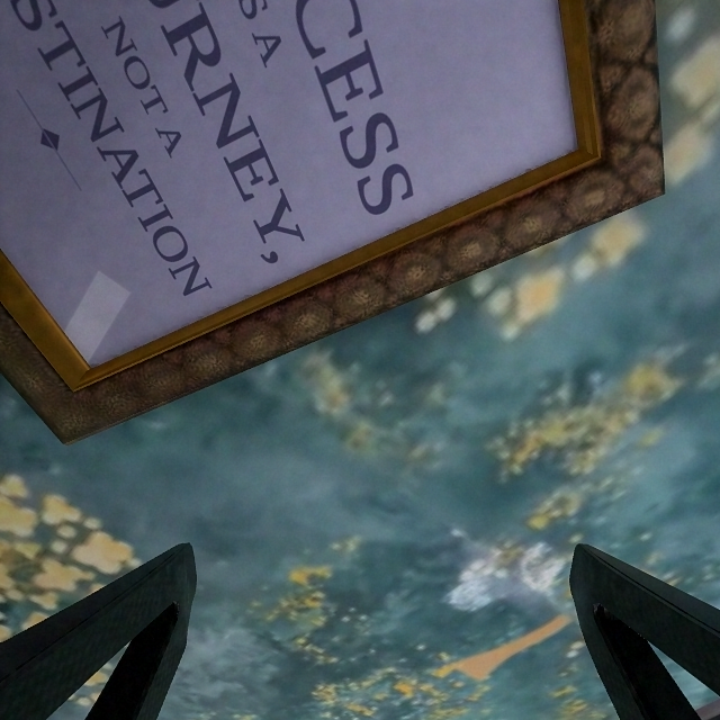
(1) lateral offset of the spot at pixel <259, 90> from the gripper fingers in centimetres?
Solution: 3.5 centimetres to the left.
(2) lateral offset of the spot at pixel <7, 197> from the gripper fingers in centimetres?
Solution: 11.9 centimetres to the left.
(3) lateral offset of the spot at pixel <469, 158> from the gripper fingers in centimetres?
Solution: 3.0 centimetres to the right.
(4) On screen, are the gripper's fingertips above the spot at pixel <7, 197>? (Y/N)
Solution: N.
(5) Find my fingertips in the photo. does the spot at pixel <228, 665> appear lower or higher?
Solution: Lower.
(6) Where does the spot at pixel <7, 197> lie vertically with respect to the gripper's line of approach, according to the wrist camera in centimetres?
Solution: 9.8 centimetres up.
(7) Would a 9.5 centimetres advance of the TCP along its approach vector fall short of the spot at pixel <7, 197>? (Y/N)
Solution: N.
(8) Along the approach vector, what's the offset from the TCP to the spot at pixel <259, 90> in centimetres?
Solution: 4.2 centimetres.
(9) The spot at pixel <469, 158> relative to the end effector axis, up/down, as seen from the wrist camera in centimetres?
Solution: 11.0 centimetres up.
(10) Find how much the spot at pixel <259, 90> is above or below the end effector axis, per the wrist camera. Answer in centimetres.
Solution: 12.7 centimetres up.
